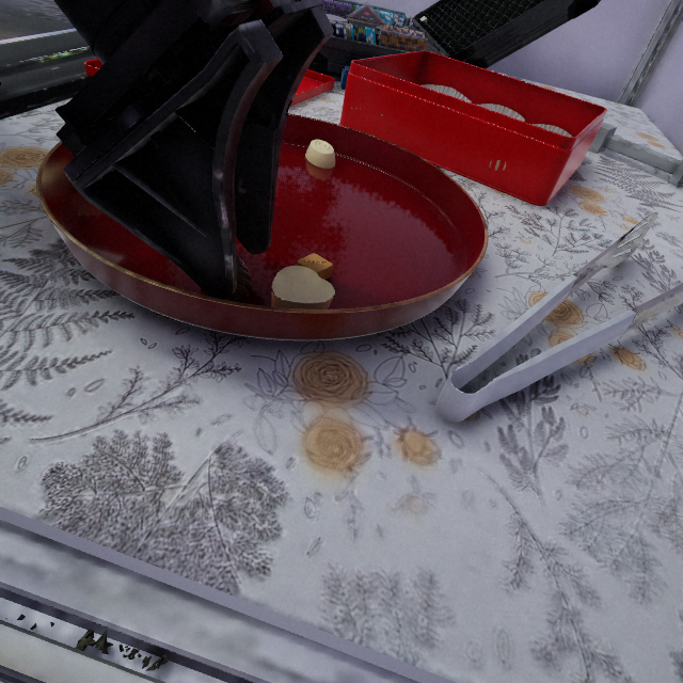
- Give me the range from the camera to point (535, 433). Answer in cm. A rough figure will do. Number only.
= 24
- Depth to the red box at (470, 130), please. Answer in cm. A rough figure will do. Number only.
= 46
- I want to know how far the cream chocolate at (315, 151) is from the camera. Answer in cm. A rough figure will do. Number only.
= 43
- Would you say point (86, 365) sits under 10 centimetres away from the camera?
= Nope
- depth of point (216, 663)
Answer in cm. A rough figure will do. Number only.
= 15
